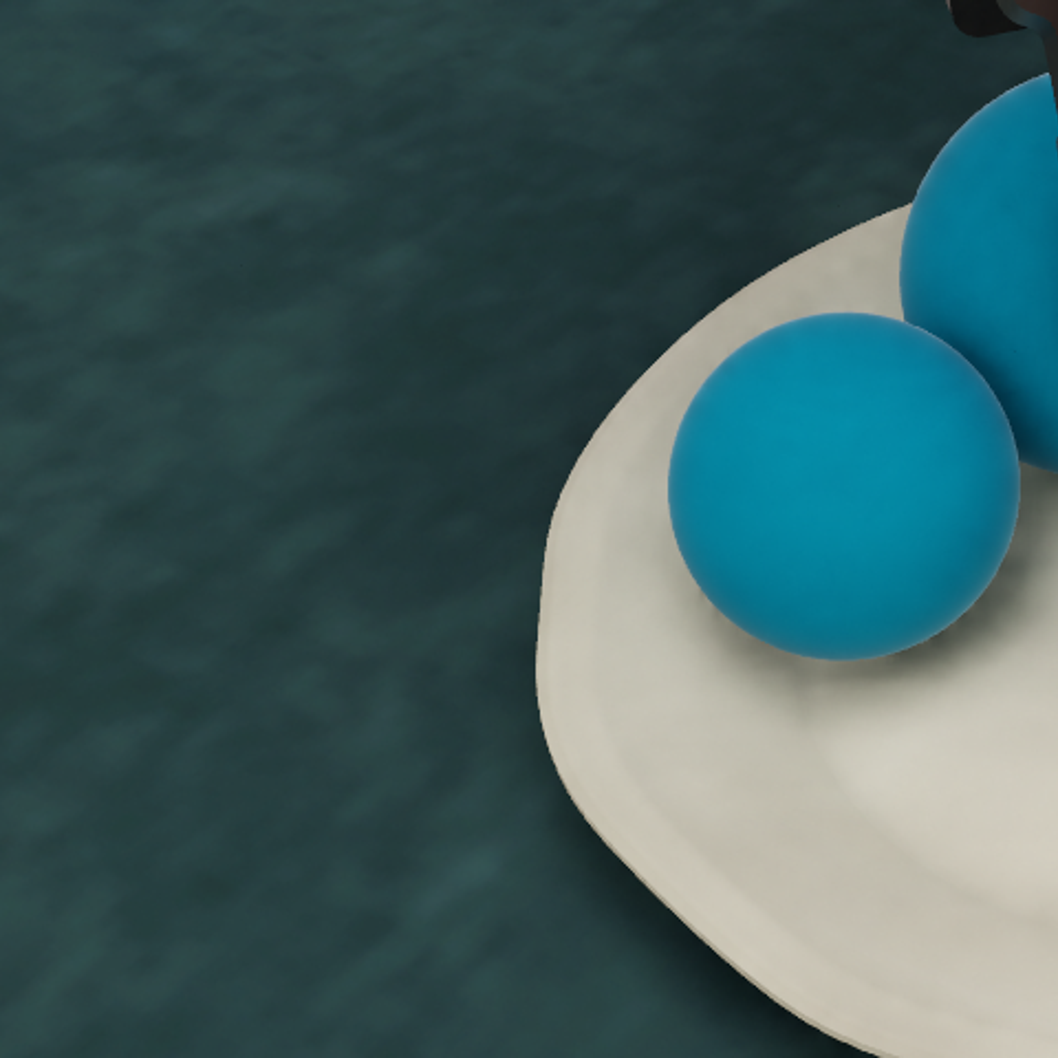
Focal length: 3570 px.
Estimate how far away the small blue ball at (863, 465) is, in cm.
50.7
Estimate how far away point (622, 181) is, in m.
0.62
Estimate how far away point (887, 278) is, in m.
0.57
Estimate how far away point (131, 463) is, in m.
0.58
